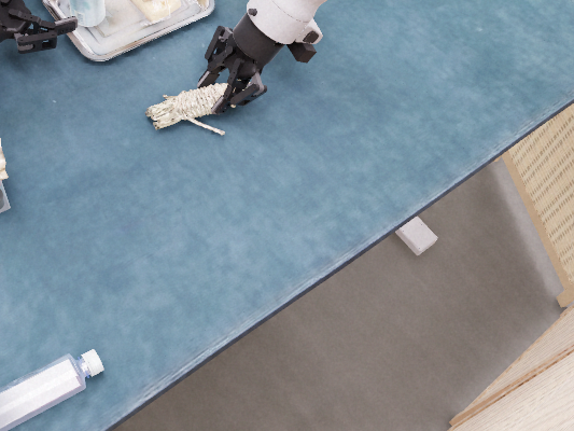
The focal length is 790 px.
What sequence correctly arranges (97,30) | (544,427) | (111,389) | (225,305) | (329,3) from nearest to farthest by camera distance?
(544,427), (111,389), (225,305), (97,30), (329,3)

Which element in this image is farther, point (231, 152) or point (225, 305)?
point (231, 152)

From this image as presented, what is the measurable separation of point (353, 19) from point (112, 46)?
434 millimetres

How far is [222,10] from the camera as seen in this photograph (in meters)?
1.41

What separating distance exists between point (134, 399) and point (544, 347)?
99.5 cm

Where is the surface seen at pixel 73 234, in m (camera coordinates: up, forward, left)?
(-0.027, 1.160, 0.310)

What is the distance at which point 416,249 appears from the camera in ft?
6.79

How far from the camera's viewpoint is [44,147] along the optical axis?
1224 millimetres

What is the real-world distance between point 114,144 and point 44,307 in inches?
11.18

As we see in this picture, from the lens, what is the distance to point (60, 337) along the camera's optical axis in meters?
1.08

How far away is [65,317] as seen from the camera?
109.9cm

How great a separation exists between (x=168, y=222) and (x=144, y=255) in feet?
0.21

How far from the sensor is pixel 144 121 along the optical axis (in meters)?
1.27

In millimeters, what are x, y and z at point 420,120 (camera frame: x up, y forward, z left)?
(163, 1352, -228)

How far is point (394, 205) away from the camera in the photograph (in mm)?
1262

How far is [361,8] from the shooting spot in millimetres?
1460

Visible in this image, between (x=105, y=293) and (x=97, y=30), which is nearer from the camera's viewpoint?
(x=105, y=293)
